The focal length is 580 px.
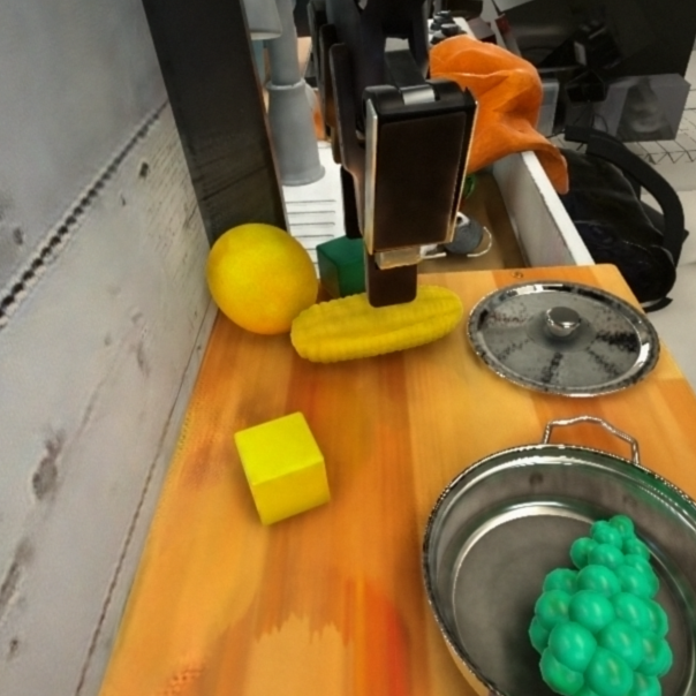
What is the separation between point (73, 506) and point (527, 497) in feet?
0.548

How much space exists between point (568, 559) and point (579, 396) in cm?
8.6

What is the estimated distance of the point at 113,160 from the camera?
231 millimetres

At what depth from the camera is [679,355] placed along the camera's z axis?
1120mm

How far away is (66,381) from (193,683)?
4.29 inches

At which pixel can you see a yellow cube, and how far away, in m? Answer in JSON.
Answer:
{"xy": [279, 460], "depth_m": 0.229}

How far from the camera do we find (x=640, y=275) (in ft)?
3.902

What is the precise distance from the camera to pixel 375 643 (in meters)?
0.201

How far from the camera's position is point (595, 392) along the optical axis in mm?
278

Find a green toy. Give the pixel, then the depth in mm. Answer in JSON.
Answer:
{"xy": [618, 619], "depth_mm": 168}

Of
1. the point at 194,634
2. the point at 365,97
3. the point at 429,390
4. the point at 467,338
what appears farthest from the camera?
the point at 467,338

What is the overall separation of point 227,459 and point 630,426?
185mm

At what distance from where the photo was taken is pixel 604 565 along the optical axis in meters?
0.186

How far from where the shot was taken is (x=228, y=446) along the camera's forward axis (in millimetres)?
275

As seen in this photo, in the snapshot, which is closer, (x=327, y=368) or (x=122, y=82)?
(x=122, y=82)

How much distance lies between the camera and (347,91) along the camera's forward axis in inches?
8.14

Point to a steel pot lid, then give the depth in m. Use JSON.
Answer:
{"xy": [568, 347], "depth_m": 0.303}

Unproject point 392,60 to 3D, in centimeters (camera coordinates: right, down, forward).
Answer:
(1.4, -8.9, 18.2)

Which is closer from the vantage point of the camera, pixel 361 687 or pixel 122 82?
pixel 361 687

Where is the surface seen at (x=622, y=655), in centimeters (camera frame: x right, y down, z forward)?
(7.6, 8.5, 16.0)
